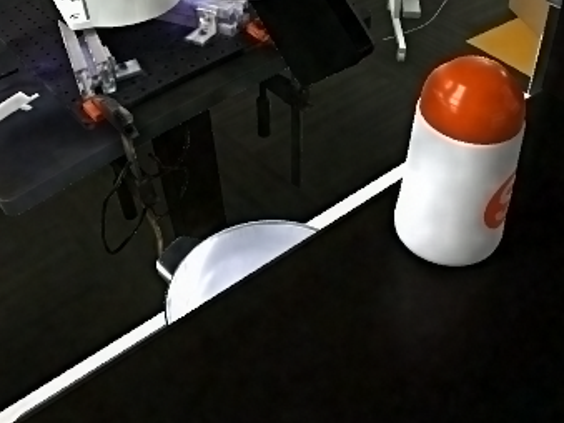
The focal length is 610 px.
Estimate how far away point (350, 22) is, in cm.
12.4
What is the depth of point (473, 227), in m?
0.17
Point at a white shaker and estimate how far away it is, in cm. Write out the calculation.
Position in the image: (441, 192)
Endpoints: (408, 149), (515, 172)
Size in the image = √((515 − 408)² + (172 − 149)²) = 109 px
Actual size ≈ 3.0 cm
Distance from the camera = focal length × actual size ÷ size in the image = 610 × 3.0 ÷ 109 = 16.8 cm
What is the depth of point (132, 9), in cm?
72.9
